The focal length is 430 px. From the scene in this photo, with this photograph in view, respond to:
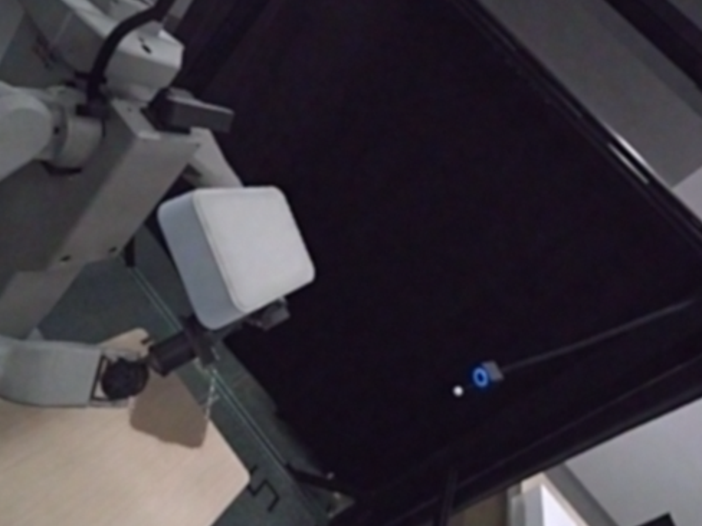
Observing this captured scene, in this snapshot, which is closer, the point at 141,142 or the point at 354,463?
the point at 141,142

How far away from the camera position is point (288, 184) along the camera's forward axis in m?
2.090

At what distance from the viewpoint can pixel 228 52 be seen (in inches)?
73.44

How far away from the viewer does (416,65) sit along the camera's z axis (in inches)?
67.21

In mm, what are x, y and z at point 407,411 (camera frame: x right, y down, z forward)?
(280, 722, 2155)

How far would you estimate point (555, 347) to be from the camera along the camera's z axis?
1.769 meters

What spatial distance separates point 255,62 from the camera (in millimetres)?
2026

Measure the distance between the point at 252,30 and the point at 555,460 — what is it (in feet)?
7.297

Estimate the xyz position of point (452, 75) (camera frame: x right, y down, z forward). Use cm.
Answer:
(40.7, -75.6, 165.5)

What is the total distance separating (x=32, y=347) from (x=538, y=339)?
1.723 m

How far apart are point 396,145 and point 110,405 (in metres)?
1.444

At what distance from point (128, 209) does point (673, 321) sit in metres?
1.701

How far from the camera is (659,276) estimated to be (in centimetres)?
156.1

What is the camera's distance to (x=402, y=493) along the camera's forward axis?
196.6cm

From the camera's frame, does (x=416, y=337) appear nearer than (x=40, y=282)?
No

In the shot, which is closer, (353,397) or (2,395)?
(2,395)

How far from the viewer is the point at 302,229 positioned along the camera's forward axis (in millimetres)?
2099
